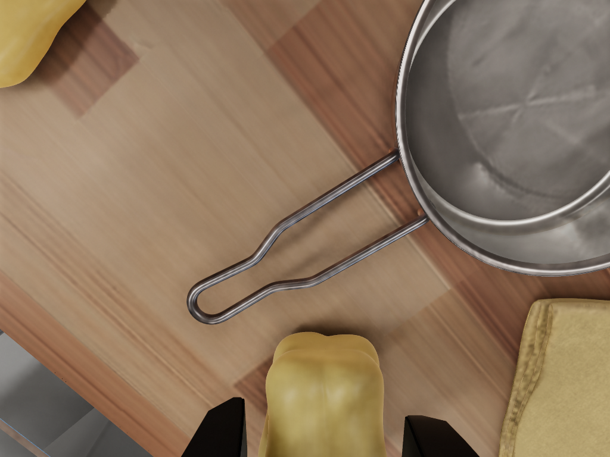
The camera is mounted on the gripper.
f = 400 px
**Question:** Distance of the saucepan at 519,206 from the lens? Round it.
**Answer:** 14 cm

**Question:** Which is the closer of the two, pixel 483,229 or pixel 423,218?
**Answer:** pixel 423,218

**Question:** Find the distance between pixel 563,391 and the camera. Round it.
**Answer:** 15 cm

